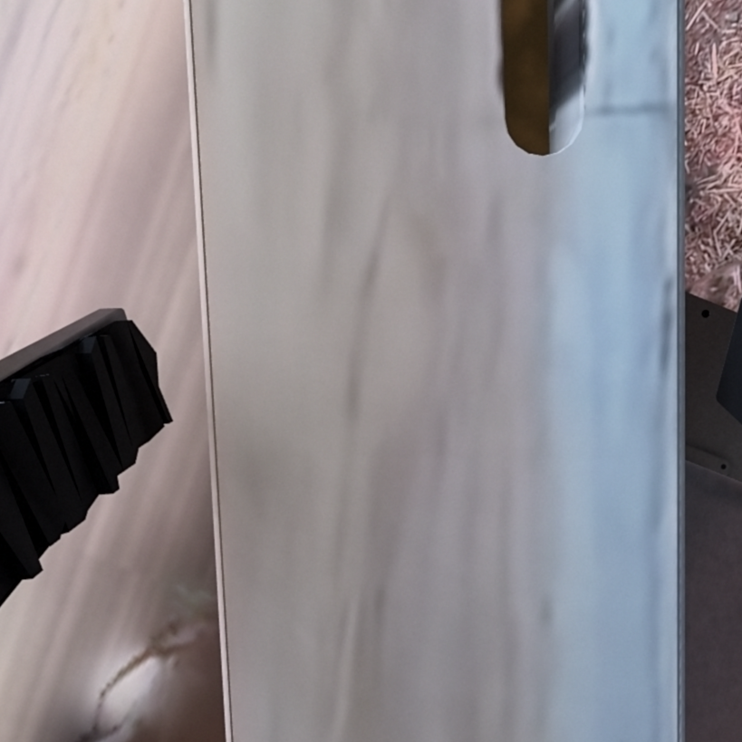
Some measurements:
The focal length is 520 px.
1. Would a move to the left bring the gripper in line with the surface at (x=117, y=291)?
Yes
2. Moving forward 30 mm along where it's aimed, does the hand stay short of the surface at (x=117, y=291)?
Yes
